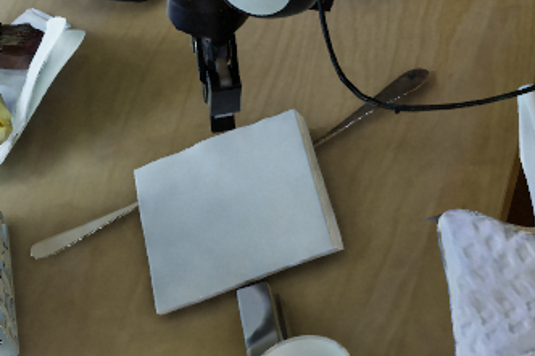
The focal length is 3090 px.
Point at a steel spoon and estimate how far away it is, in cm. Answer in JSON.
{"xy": [60, 240], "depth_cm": 276.6}
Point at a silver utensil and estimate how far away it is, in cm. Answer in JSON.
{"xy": [403, 81], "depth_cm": 279.1}
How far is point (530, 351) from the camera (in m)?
2.33
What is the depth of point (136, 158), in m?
2.82
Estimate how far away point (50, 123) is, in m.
2.88
